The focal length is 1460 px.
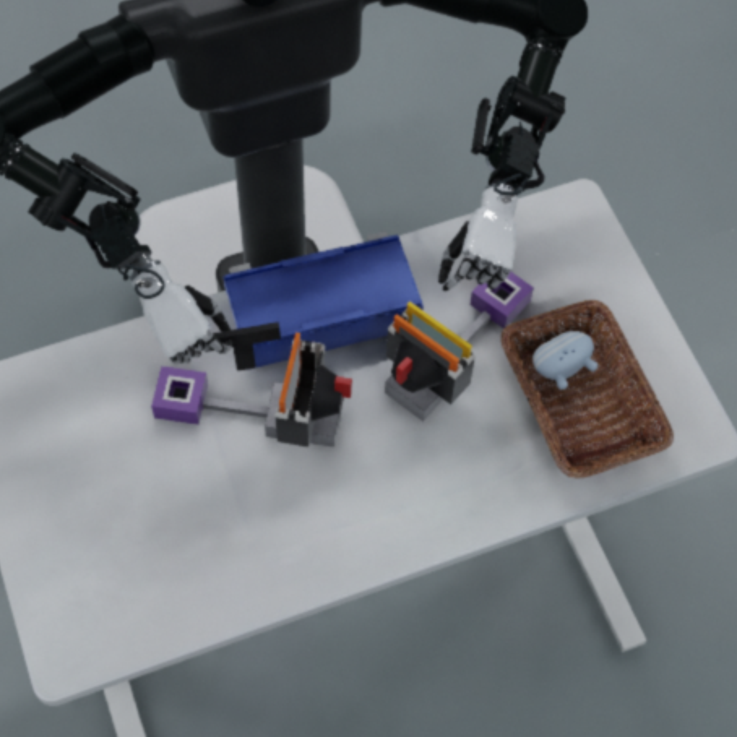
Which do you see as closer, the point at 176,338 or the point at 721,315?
the point at 176,338

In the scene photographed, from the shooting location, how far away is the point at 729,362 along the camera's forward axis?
339.3 centimetres

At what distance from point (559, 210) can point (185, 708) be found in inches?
49.61

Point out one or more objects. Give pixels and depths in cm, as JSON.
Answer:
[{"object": "brown basket", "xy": [606, 377], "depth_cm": 247.2}, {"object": "blue toy", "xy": [567, 348], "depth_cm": 242.9}, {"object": "stand", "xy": [413, 370], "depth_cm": 232.7}]

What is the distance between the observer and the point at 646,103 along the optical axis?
3.75 m

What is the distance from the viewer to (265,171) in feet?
8.33

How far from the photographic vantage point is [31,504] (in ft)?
7.72

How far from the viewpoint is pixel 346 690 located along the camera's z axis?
3012 mm

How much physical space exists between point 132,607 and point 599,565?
120.3cm

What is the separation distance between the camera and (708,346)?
11.196 feet

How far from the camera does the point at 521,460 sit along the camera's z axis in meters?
2.41

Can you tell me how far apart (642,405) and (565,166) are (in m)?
1.36

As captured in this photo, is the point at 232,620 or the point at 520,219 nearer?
the point at 232,620

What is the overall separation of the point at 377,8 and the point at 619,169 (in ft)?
2.60

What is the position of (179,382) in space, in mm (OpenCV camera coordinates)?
(-313, 23, 2418)

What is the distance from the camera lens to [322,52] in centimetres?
228.1

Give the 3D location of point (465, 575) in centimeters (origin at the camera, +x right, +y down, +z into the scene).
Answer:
(20.6, 44.1, 313.5)

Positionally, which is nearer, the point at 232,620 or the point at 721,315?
the point at 232,620
